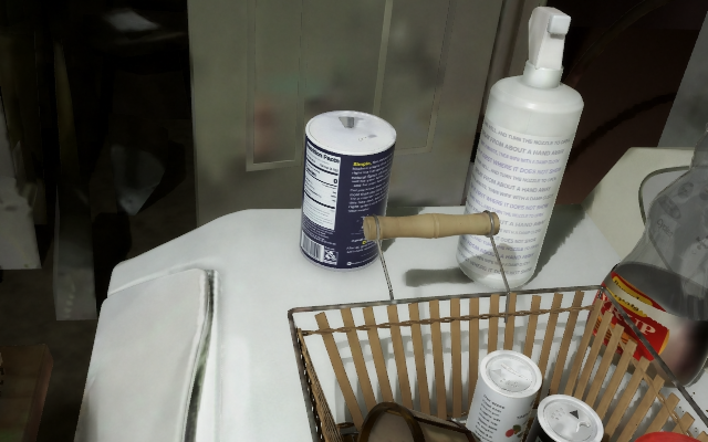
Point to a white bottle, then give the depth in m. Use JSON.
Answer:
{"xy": [544, 136], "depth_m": 0.605}

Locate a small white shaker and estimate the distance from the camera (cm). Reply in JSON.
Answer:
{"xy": [509, 397], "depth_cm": 46.5}

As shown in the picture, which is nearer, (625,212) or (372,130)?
(372,130)

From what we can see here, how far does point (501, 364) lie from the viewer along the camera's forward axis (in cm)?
48.7

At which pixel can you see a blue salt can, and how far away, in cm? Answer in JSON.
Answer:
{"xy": [340, 177], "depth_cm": 64.6}

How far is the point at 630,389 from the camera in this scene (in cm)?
51.2

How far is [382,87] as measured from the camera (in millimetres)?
1829

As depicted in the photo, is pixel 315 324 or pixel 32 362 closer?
pixel 315 324

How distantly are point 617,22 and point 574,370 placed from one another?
1.279 m

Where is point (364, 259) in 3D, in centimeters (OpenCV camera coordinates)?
(1.0, 3.8, 70.8)

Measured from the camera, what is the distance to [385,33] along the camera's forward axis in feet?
5.727

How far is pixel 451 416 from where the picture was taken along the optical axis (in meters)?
0.553

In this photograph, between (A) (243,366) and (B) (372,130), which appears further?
(B) (372,130)

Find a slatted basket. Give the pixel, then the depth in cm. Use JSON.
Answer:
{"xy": [458, 224], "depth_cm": 56.3}

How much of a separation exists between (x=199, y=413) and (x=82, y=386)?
1.251 meters

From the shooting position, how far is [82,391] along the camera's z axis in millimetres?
1704

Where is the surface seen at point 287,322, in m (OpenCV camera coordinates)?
(-0.061, 0.092, 0.642)

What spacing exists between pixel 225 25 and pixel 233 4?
0.051 m

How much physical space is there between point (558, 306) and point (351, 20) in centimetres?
127.6

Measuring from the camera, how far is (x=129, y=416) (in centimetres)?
60.1

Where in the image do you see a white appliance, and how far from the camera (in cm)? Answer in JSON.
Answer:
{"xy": [146, 314], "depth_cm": 70.3}

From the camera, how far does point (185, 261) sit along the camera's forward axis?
75.1 centimetres
